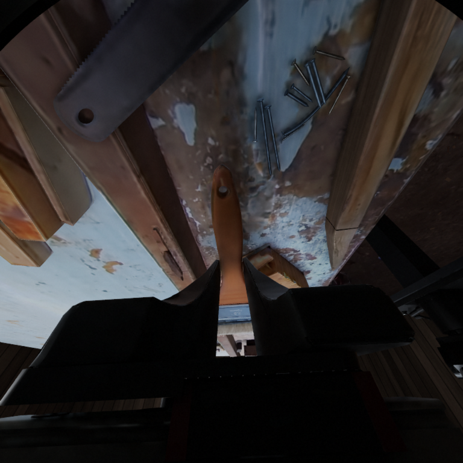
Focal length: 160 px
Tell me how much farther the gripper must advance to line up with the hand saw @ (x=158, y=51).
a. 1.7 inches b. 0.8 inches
b
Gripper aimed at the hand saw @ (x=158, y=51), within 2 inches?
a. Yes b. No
b
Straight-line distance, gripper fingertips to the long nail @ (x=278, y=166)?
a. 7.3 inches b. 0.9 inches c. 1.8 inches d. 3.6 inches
d
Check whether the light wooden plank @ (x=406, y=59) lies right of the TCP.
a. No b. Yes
b
